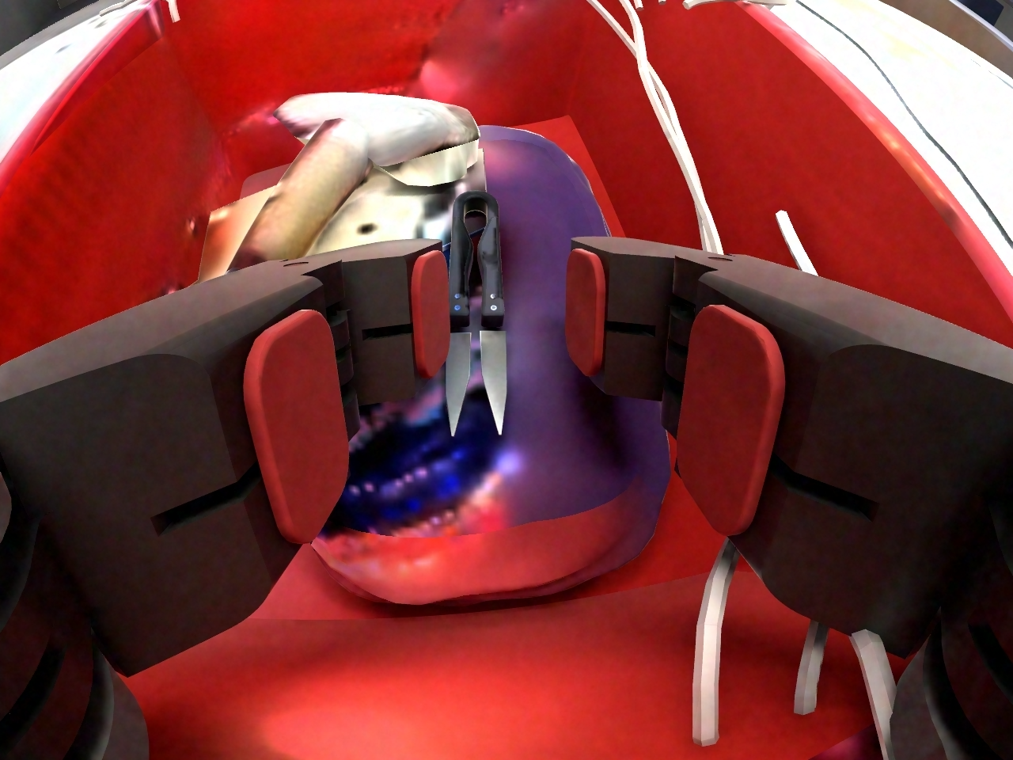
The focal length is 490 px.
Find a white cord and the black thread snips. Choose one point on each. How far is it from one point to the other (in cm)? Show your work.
White cord: at (704, 637), depth ≈ 6.6 cm
Black thread snips: at (458, 312), depth ≈ 17.4 cm
Offset across the image ≈ 8.1 cm
Depth offset = 17.4 − 6.6 = 10.8 cm
Total distance = √(offset across the image² + depth offset²) = √(8.1² + 10.8²) = 13.5 cm
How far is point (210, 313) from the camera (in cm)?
5.9
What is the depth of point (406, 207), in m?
0.210
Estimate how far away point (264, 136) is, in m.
0.268
